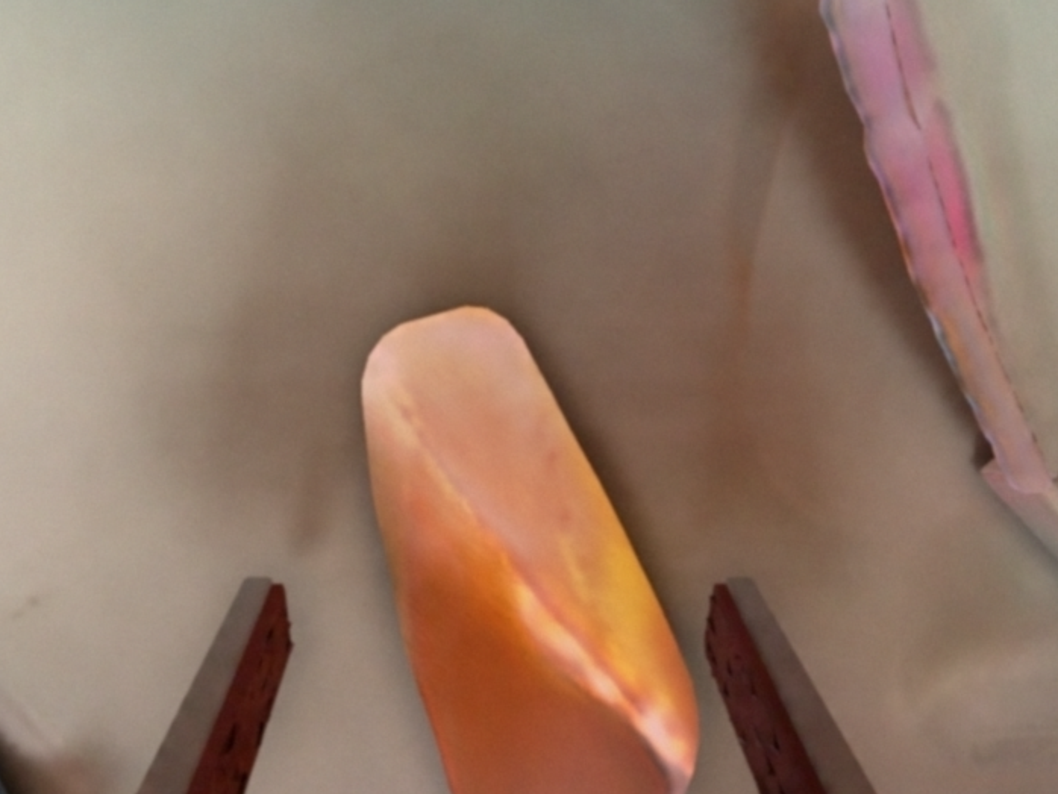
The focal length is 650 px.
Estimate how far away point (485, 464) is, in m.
0.144
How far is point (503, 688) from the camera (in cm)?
13.4
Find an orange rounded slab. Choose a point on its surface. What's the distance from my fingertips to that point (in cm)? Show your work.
Where the fingertips would meet: at (498, 616), depth: about 12.5 cm
Orange rounded slab: at (555, 653), depth: about 13.5 cm
Forward = object depth - fingertip depth = 13.5 - 12.5 = 1.0 cm
Right of the fingertips: about 1.2 cm
Down from the fingertips: about 1.3 cm
Straight-line distance = sqrt(forward^2 + right^2 + down^2) = sqrt(1.0^2 + 1.2^2 + 1.3^2) = 2.0 cm
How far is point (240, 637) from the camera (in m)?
0.109
